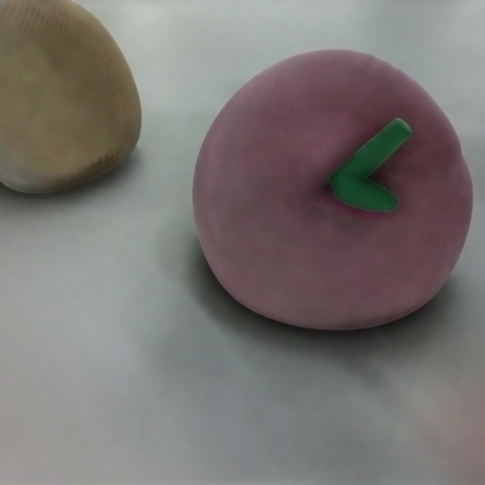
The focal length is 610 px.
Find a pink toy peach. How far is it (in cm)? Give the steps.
Position in the image: (380, 211)
Endpoints: (285, 58), (374, 326)
Apparent size = sqrt((374 - 285)**2 + (326 - 58)**2) = 282 px
True size ~ 6.4 cm
Depth = focal length * true size / apparent size = 610 * 6.4 / 282 = 13.8 cm
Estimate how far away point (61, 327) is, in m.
0.139
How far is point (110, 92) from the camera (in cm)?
17.7
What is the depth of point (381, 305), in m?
0.134
